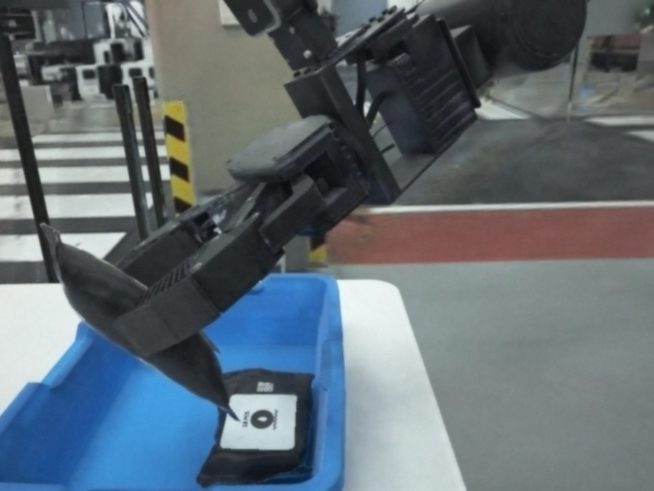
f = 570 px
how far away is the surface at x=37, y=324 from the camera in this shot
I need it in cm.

67.4 cm.

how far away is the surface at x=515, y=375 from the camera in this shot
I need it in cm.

190.3 cm.

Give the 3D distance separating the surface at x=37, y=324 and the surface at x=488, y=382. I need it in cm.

151.9 cm.

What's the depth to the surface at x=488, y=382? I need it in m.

1.867 m.

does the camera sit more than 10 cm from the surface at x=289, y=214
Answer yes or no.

Yes.

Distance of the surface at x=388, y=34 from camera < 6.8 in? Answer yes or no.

No.

